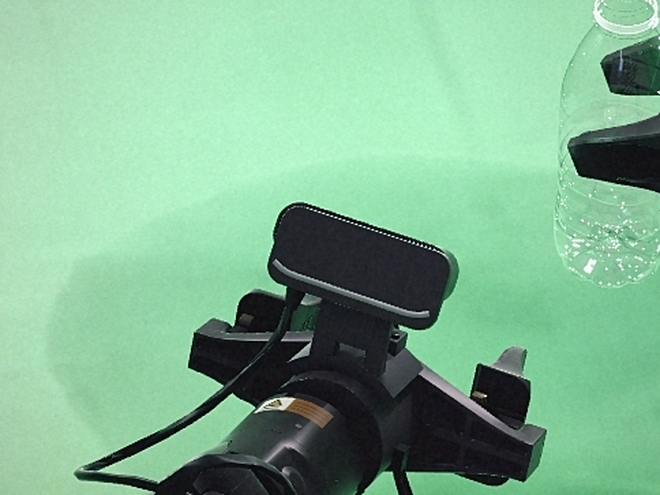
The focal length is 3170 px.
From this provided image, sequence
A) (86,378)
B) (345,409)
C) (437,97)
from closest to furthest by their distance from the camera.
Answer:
(345,409), (86,378), (437,97)

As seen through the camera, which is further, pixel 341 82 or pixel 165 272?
pixel 341 82

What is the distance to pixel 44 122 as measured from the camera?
1.823 metres

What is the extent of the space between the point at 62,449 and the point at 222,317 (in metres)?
0.125

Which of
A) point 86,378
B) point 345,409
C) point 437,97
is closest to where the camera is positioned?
point 345,409

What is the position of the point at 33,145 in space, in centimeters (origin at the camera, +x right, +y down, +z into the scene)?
(-16.9, -5.8, 180.9)

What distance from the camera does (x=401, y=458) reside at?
53.56 inches

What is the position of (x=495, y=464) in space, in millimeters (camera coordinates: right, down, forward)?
(73, 95, 1388)

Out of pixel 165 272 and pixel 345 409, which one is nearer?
pixel 345 409

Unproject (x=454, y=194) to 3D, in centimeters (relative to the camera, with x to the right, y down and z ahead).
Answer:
(7.0, -3.0, 177.8)

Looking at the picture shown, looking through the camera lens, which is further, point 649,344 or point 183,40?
point 183,40

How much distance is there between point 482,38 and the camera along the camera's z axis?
187.4 cm

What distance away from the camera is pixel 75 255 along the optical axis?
1.744 m

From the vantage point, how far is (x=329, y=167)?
1795mm

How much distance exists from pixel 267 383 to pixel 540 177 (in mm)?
409

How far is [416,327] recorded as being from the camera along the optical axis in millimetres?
1339

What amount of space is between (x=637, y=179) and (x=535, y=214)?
9.28 inches

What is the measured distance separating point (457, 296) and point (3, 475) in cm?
26.9

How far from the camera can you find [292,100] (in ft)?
6.022

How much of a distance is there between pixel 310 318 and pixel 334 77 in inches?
16.48

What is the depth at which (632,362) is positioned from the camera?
5.526 ft

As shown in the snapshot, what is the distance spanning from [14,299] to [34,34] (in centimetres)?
22.1

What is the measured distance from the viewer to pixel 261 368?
1414 mm
